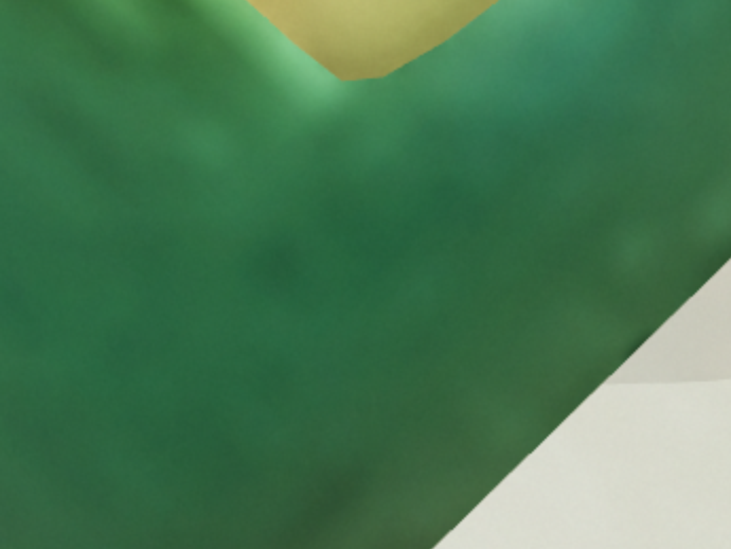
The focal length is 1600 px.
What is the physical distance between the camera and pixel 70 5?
0.082 m

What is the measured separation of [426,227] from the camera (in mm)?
83

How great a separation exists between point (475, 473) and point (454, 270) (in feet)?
0.035

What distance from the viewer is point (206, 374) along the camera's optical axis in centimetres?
8.4

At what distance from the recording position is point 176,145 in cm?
8.2

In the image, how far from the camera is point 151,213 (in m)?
0.083

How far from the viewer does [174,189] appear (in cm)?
8.3

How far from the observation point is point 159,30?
8.2 centimetres

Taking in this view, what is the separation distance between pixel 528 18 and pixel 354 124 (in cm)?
1.0

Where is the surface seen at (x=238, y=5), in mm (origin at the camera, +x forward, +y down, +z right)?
(82, -14, -7)

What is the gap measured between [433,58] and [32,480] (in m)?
0.031

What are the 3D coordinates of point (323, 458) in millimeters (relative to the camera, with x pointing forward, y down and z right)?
(84, 10, -2)

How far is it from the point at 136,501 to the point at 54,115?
0.068 feet

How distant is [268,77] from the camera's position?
8.2 centimetres

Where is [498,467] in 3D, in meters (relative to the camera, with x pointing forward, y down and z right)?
(0.084, 0.010, 0.007)

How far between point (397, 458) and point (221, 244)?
1.4 centimetres

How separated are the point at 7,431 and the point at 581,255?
3.1cm

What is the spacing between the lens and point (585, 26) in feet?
0.268
